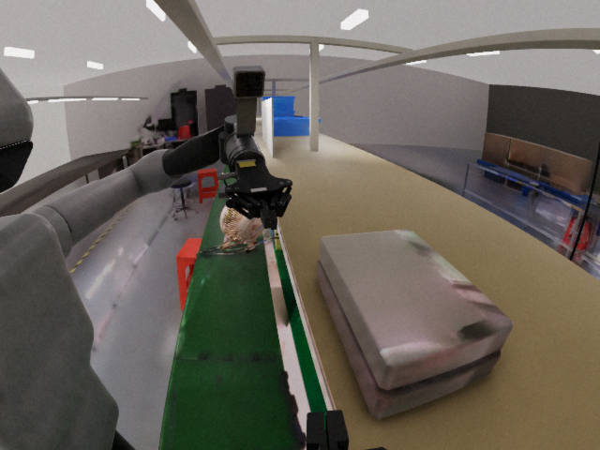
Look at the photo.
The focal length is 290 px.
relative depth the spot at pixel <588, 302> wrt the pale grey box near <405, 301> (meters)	0.03
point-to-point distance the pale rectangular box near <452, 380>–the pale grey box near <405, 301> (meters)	0.07
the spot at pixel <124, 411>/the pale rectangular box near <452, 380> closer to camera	pale rectangular box near <452, 380>
